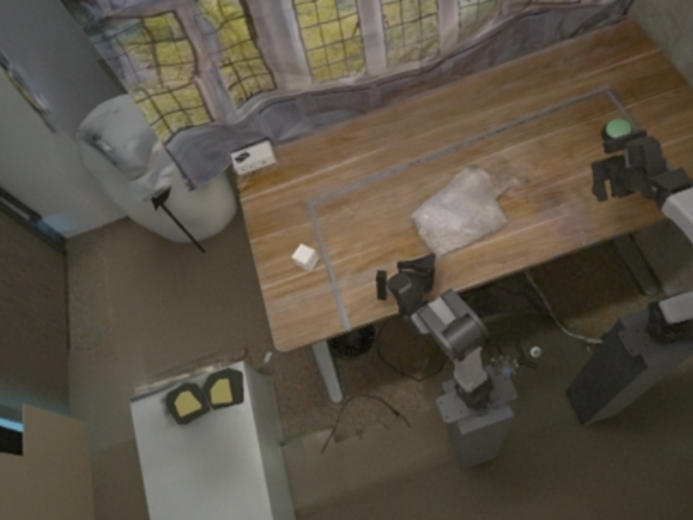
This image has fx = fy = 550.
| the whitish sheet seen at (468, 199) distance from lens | 1.67 metres |
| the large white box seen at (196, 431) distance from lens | 2.11 metres |
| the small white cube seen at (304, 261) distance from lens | 1.65 metres |
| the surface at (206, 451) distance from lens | 2.07 metres |
